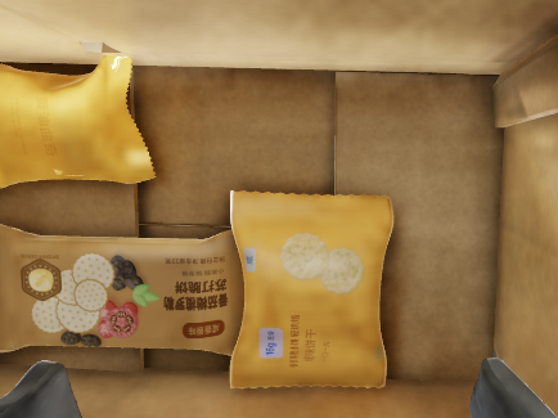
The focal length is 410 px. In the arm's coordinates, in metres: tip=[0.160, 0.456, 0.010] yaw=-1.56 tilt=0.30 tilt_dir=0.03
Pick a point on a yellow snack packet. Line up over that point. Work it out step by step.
Yellow snack packet: pixel (325, 242)
Going straight down, the gripper lands at: (302, 267)
Offset right in the picture ≈ 0.011 m
Offset up in the picture ≈ 0.011 m
Picture right, in the arm's axes = (cos(yaw), sin(yaw)) = (cos(-1.56), sin(-1.56)) = (0.011, -1.000)
Picture up, in the arm's axes = (-sin(yaw), cos(yaw)) = (1.000, 0.011)
Move = offset right · picture right + offset up · picture up = 0.011 · (0.011, -1.000) + 0.011 · (1.000, 0.011) = (0.011, -0.011) m
New position = tip + move = (0.160, 0.456) + (0.011, -0.011) = (0.171, 0.445) m
Distance to move = √(0.011² + (-0.011)²) = 0.016 m
Lined up before the move (within 0.02 m)? 0.016 < 0.02, so yes
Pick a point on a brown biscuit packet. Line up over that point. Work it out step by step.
Brown biscuit packet: pixel (35, 279)
Going straight down, the gripper lands at: (302, 267)
Offset right in the picture ≈ -0.127 m
Offset up in the picture ≈ -0.008 m
Picture right, in the arm's axes = (cos(yaw), sin(yaw)) = (cos(-1.56), sin(-1.56)) = (0.011, -1.000)
Picture up, in the arm's axes = (-sin(yaw), cos(yaw)) = (1.000, 0.011)
Move = offset right · picture right + offset up · picture up = -0.127 · (0.011, -1.000) + (-0.008) · (1.000, 0.011) = (-0.009, 0.127) m
New position = tip + move = (0.160, 0.456) + (-0.009, 0.127) = (0.151, 0.583) m
Distance to move = √((-0.009)² + 0.127²) = 0.127 m
Lined up before the move (within 0.02 m)? 0.127 ≥ 0.02, so no
